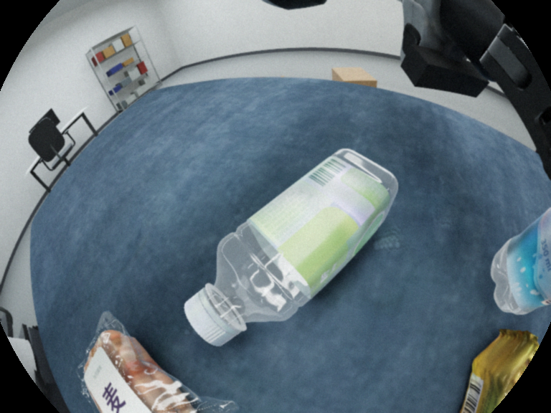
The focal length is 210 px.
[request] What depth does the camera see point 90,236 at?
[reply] 21.2 cm
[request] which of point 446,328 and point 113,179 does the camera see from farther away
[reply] point 113,179
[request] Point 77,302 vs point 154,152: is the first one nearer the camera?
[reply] yes
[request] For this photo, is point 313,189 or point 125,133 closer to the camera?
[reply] point 313,189
